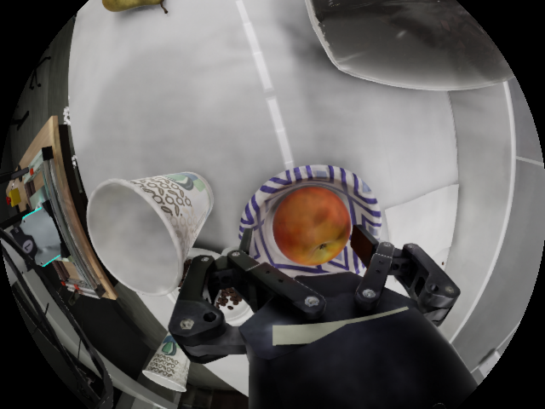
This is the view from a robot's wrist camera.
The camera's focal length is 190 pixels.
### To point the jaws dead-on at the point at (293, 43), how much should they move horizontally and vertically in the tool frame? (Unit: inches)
0.2 inches to the left; 7.6 inches up

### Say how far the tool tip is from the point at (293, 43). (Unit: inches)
~7.8 inches

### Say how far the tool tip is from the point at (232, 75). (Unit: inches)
~6.9 inches

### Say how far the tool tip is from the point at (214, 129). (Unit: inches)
~5.4 inches

